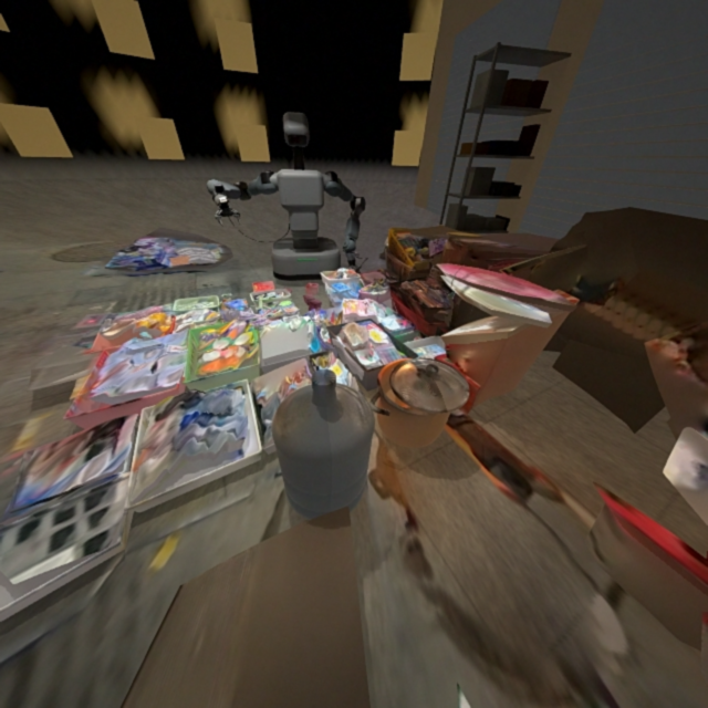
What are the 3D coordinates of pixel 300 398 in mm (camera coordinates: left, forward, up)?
(142, 680, -118)

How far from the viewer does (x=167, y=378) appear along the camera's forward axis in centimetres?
109.8

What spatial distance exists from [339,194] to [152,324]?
4.810 feet

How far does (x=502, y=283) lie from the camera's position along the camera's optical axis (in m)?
1.016

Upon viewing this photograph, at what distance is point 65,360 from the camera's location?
118.4cm

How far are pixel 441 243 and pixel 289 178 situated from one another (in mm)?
1108

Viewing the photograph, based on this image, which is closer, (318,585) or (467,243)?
(318,585)

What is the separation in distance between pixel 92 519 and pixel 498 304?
4.614 ft

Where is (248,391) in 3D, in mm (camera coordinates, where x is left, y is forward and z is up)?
(449, 1094, -158)

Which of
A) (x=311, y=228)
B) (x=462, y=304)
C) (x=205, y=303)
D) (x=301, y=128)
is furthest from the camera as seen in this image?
(x=311, y=228)

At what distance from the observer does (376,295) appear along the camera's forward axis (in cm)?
167.2

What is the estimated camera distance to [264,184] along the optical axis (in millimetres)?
1703

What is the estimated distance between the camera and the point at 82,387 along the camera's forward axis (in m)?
1.044

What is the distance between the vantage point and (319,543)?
0.605m

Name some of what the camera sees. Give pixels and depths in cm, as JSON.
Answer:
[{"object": "big water bottle", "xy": [309, 445], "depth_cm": 59.9}, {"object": "lidded cooking pot", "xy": [415, 399], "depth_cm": 83.7}, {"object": "large orange-tan container", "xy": [490, 357], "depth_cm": 92.3}]

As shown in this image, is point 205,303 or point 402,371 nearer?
point 402,371

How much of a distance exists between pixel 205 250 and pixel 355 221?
1.504 meters

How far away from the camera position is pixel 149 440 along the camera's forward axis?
90.9cm
